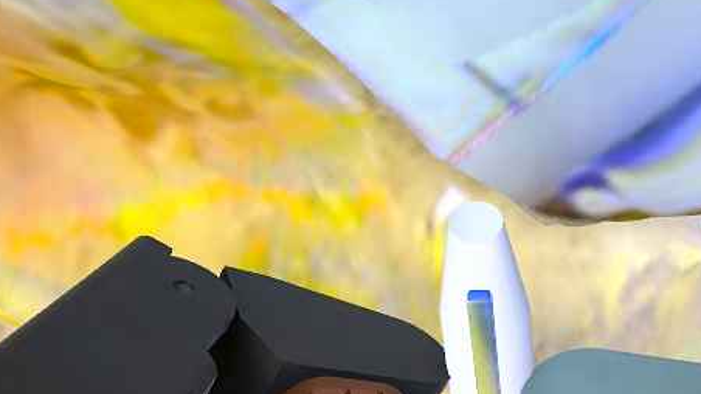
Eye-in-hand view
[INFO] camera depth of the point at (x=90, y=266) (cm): 17.9
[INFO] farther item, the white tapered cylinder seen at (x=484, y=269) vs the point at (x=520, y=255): point at (x=520, y=255)
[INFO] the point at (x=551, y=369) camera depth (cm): 11.4
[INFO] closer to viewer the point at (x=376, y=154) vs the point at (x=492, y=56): point at (x=492, y=56)
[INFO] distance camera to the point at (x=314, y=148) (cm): 17.7
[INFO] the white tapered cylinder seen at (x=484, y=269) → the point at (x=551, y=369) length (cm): 2.1
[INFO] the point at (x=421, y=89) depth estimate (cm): 15.9
